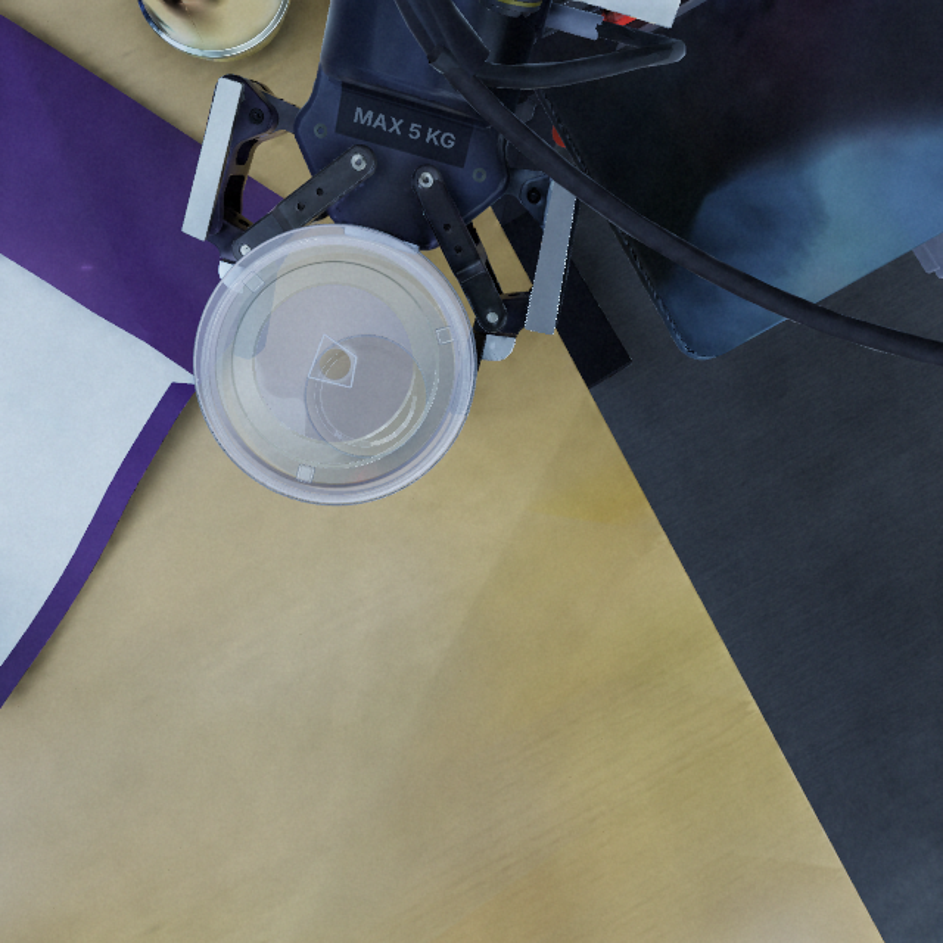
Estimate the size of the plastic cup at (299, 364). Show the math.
Real size ~ 10.0 cm
Edges: (193, 364), (477, 364)
Size in pixels = 477 - 193 = 284 px
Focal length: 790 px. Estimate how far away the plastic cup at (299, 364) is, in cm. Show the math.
Distance = focal length * real size / size in pixels = 790 * 10.0 / 284 = 27.8 cm
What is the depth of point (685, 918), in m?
0.408
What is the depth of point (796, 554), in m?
1.157
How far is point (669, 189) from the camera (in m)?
0.399
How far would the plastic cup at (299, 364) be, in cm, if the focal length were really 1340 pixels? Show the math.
Distance = focal length * real size / size in pixels = 1340 * 10.0 / 284 = 47.2 cm
